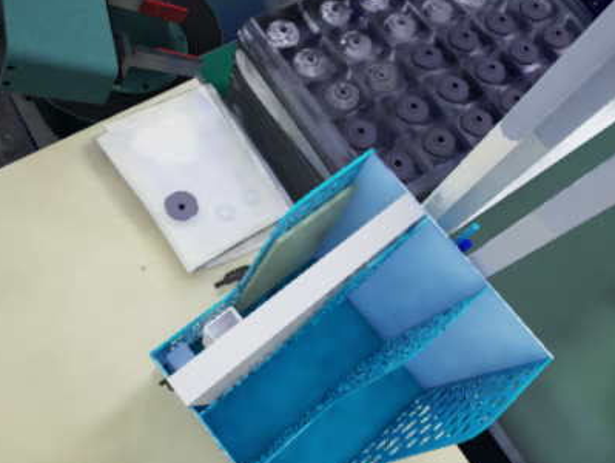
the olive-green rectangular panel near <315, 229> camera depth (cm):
63
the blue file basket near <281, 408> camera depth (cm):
74
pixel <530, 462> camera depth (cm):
81
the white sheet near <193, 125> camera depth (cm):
82
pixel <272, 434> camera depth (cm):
73
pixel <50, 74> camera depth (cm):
43
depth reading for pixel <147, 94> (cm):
139
